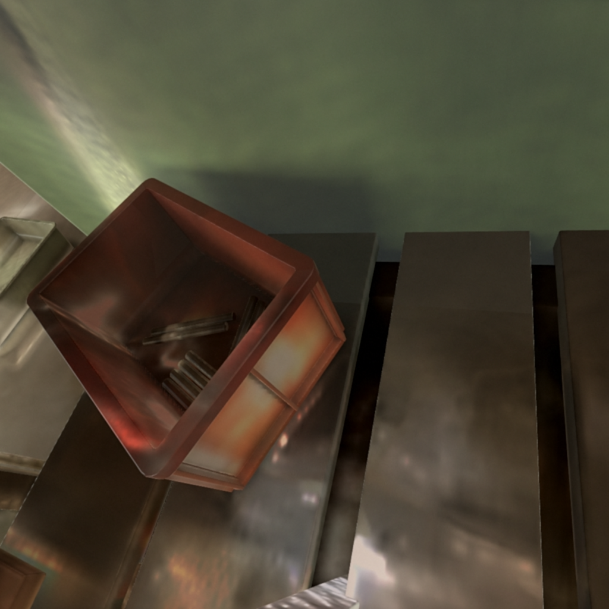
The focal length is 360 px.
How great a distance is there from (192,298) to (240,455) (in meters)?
0.260

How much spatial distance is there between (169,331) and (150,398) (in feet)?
0.466

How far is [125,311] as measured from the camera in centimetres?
52.0

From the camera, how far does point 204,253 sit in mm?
565

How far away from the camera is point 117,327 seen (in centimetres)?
52.0

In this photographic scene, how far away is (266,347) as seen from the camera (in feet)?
0.997

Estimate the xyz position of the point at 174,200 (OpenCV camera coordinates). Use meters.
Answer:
(-0.157, -0.126, 0.438)

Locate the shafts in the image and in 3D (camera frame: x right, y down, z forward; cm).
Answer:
(176, 332), at (-17.7, 3.8, 50.2)

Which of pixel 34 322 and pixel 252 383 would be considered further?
pixel 34 322

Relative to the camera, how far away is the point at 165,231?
52.0 cm

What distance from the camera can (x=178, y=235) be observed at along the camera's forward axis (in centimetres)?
53.8

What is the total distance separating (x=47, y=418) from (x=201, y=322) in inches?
17.52

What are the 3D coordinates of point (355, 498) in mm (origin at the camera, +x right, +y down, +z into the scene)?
(66, 248, 464)

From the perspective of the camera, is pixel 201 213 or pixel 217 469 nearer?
pixel 217 469

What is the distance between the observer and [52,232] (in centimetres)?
89.8

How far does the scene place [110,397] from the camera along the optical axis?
1.023 ft

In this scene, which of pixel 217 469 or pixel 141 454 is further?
pixel 217 469

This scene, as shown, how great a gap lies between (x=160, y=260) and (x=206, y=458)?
12.41 inches
